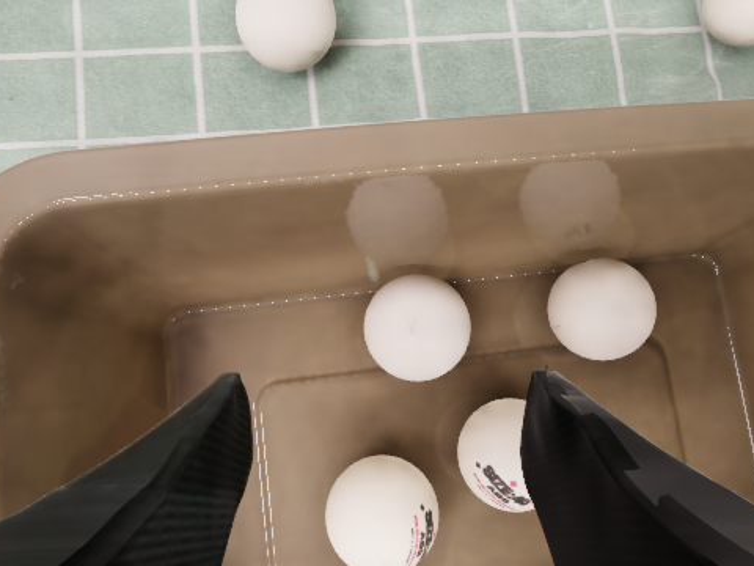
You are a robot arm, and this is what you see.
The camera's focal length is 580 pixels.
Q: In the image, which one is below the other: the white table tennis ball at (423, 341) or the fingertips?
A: The fingertips.
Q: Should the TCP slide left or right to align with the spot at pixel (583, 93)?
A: right
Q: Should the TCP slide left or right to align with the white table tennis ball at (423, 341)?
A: right
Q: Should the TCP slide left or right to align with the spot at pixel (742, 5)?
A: right
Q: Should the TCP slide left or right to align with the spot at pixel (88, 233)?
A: left
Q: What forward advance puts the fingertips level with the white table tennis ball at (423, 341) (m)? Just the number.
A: 0.078
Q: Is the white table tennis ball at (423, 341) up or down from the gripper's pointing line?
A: down
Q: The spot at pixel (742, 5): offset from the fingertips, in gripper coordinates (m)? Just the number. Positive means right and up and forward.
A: [0.152, 0.082, 0.180]
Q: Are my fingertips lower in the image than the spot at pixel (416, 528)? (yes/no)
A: No.
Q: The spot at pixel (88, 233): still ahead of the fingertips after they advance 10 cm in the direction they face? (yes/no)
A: No.
